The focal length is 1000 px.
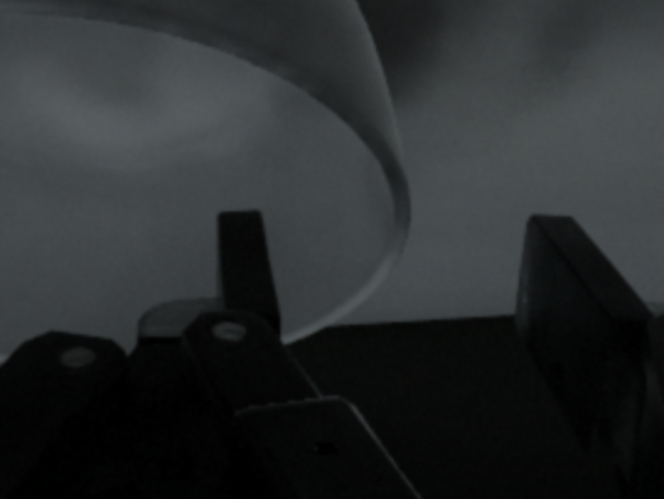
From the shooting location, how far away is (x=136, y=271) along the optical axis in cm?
22.4

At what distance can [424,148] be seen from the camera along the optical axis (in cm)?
23.7

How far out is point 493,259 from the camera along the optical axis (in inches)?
11.22

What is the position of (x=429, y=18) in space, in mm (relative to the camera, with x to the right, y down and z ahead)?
(19, -46, 198)

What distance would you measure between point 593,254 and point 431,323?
0.163m

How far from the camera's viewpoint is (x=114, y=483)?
119 mm

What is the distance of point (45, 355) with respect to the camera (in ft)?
0.377

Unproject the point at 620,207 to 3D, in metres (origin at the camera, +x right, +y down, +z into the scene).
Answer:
(0.072, -0.011, 0.264)

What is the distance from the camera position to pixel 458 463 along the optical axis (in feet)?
0.968

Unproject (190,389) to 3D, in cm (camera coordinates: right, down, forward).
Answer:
(-1.7, 1.7, 12.1)

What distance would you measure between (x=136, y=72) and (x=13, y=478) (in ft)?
0.395

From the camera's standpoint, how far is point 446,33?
0.202 metres

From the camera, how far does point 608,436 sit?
0.471 feet

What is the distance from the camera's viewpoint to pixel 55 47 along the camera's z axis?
0.632 ft
